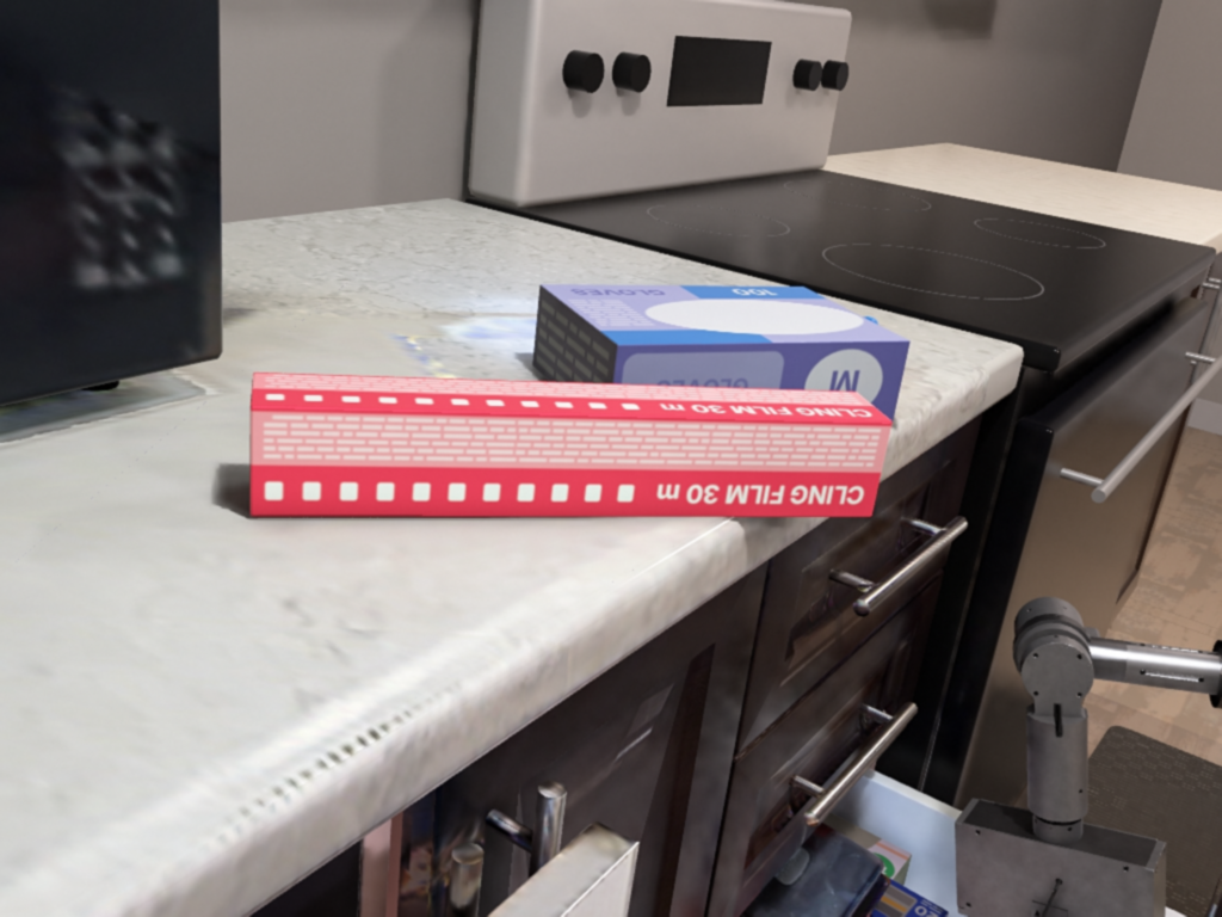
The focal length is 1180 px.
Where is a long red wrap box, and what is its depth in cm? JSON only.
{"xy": [602, 434], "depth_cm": 54.4}
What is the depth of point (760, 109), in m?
1.59
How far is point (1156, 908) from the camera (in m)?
0.88
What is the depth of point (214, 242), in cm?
61.1
